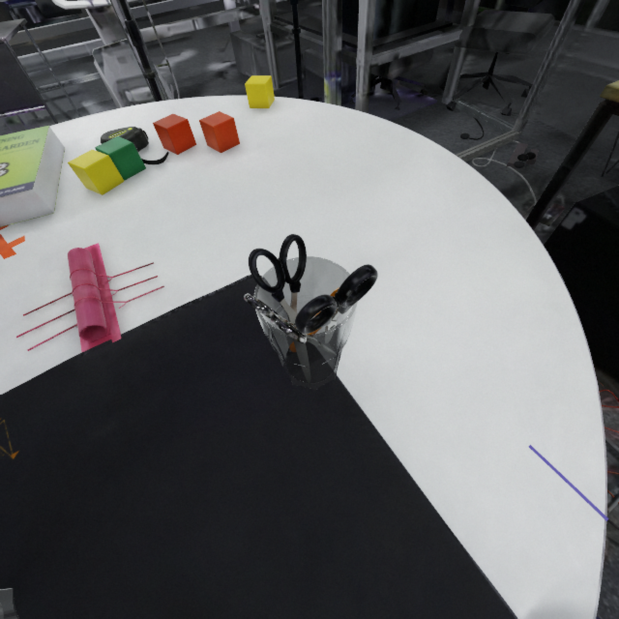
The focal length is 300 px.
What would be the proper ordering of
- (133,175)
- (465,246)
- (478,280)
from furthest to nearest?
(133,175)
(465,246)
(478,280)

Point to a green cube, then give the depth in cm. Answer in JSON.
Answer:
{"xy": [130, 163], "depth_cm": 55.8}

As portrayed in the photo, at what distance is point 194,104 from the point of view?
2.474ft

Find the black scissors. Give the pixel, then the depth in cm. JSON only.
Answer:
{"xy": [354, 283], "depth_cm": 17.8}

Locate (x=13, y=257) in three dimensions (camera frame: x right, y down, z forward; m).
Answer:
(-0.449, -0.078, 0.457)

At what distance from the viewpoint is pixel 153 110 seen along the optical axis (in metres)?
0.750

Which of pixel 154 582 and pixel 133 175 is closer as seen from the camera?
pixel 154 582

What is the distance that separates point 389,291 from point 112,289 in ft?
1.180

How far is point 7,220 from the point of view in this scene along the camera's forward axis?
50.0 centimetres

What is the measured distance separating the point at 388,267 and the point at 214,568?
13.78 inches

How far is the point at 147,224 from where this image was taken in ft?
1.586

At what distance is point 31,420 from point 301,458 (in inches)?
10.90

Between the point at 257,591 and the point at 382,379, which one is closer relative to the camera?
the point at 257,591

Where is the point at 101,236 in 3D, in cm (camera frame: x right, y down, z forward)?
(-32.7, -11.4, 47.4)

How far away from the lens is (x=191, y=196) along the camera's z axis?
1.710 feet

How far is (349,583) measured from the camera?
219 millimetres

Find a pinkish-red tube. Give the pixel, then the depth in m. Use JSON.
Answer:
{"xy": [93, 281], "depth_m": 0.388}

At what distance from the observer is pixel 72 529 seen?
0.249 meters

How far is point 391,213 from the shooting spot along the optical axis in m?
0.462

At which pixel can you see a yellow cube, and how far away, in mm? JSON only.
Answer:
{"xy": [93, 163], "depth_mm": 509}

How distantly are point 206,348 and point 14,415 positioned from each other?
0.200 m
